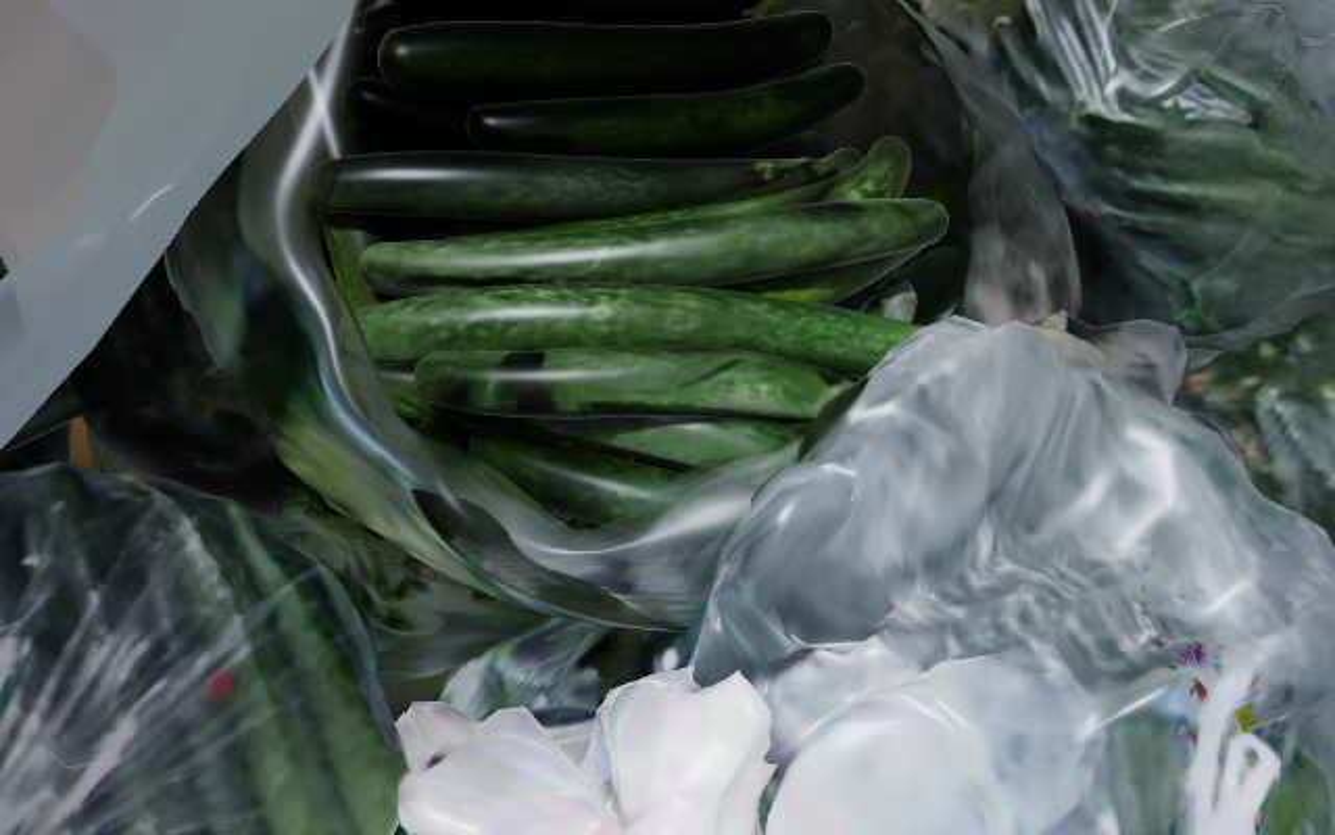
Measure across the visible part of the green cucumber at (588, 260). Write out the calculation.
True size ≈ 31.8 cm
Edge pixels: (363, 281), (946, 227)
Apparent size = √((946 - 363)² + (281 - 227)²) = 585 px
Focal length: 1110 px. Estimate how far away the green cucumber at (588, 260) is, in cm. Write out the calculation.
Distance = focal length × true size / apparent size = 1110 × 31.8 / 585 = 60.3 cm
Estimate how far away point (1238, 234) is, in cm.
91.0
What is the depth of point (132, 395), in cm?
67.9
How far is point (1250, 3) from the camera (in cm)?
86.1
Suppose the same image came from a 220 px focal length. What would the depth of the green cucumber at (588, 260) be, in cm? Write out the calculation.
Distance = focal length × true size / apparent size = 220 × 31.8 / 585 = 12.0 cm
